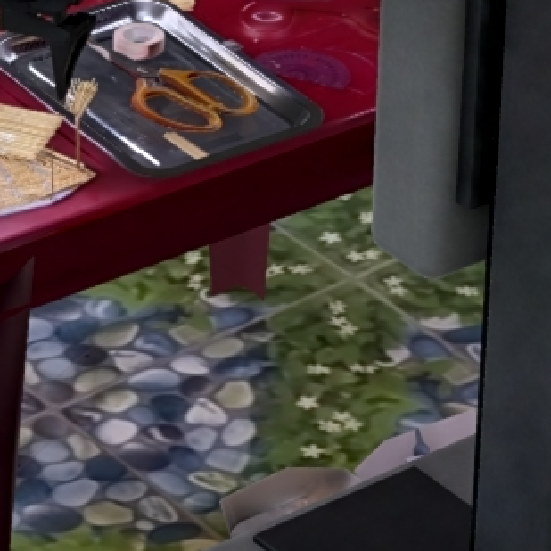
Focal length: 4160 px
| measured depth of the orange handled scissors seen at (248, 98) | 3.92 m. |
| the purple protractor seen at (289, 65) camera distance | 4.02 m. |
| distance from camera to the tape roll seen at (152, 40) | 4.02 m. |
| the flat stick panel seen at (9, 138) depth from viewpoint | 3.85 m. |
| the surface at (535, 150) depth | 3.44 m. |
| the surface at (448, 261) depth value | 3.56 m. |
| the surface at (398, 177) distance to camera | 3.55 m. |
